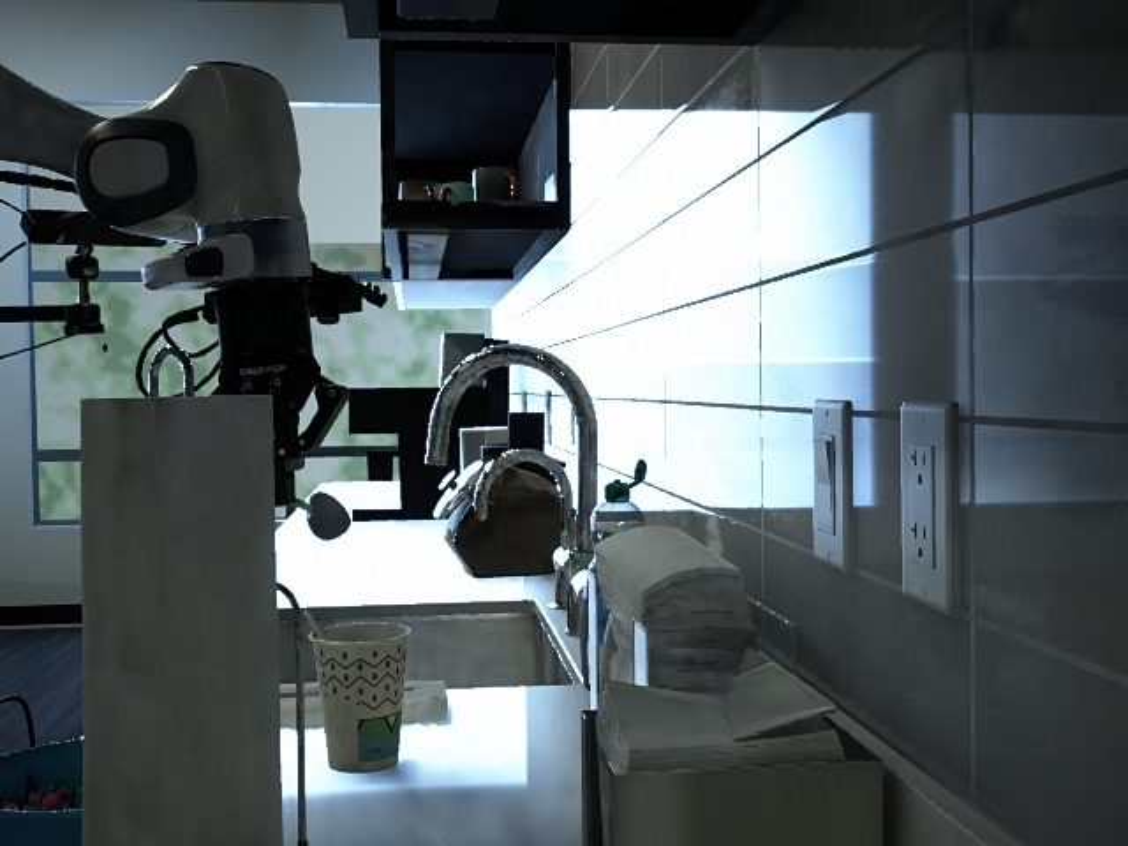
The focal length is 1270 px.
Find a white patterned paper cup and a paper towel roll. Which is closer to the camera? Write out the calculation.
White patterned paper cup: at (363, 735), depth ≈ 107.8 cm
Paper towel roll: at (200, 663), depth ≈ 68.3 cm
Comparison: 68.3 < 107.8
Answer: paper towel roll
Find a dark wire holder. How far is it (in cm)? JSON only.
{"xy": [304, 827], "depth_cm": 77.4}
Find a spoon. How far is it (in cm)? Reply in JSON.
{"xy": [321, 506], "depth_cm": 116.4}
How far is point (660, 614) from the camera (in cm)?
93.9
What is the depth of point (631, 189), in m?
1.65
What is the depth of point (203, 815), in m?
0.69
